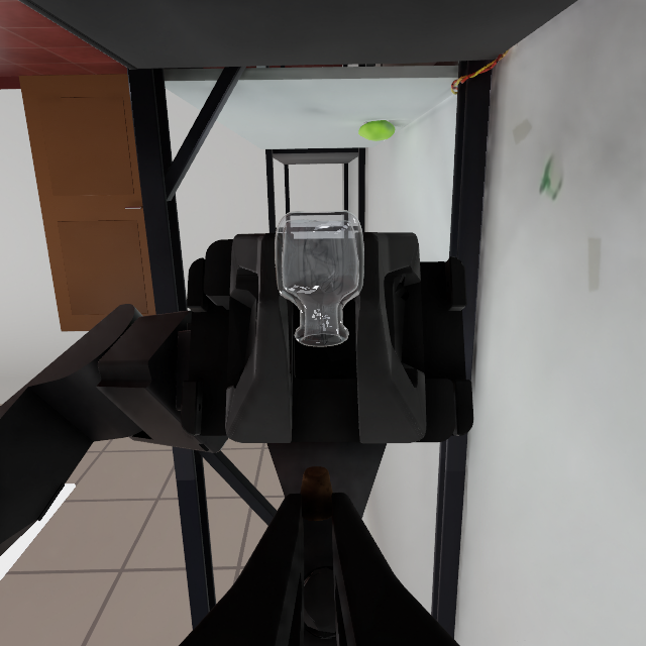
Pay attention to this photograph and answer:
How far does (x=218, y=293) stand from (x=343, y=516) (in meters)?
0.10

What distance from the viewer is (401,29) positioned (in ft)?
1.39

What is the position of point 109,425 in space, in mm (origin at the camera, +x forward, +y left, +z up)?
(464, 199, -96)

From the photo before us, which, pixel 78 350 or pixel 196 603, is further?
pixel 196 603

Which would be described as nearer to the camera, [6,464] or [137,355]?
[137,355]

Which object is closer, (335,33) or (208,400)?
(208,400)

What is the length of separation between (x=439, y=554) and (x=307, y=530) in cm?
69.6

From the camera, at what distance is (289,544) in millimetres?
81

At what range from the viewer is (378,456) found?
7.17 inches

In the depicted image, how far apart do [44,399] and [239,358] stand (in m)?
0.39

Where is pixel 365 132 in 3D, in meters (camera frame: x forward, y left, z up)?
(1.024, -0.089, 0.393)

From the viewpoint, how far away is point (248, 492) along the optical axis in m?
0.72

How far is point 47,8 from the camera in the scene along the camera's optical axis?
36.0 cm

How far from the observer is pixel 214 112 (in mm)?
581

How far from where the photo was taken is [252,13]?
0.38 metres

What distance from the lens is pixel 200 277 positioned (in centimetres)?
18.3

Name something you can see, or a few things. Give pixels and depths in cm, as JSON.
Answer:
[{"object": "clear bottle", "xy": [330, 275], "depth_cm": 8.6}]

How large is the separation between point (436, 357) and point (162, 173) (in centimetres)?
49.8
